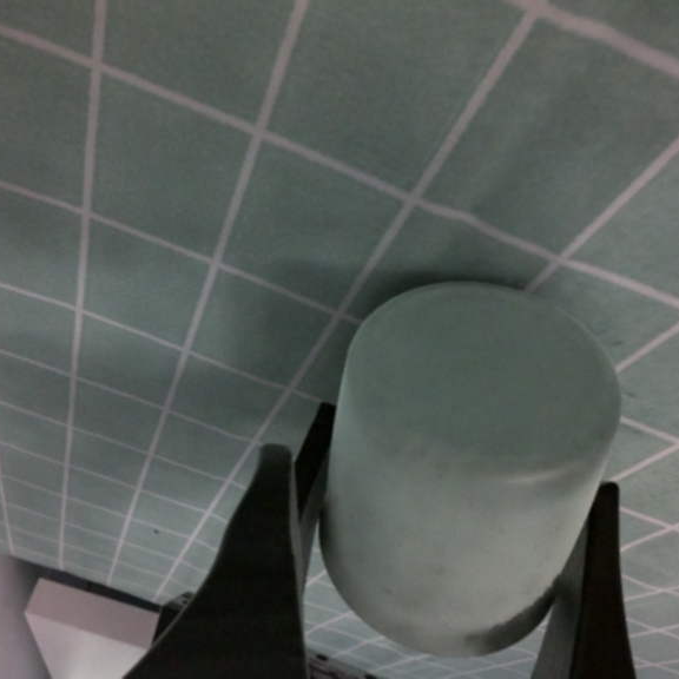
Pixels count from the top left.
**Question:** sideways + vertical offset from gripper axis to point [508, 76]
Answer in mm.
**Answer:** The sideways and vertical offset from the gripper's axis to point [508, 76] is 5 millimeters to the left and 67 millimeters up.

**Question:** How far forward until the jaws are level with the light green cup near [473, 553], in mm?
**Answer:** The light green cup near [473, 553] is 6 millimeters ahead.

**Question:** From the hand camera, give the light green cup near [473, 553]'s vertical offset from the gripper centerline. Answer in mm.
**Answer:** 29 millimeters down in the wrist view.

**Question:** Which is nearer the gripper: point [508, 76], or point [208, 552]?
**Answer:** Closest is point [508, 76].

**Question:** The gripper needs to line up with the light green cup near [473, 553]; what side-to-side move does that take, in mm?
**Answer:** Maybe 5 millimeters to the left.

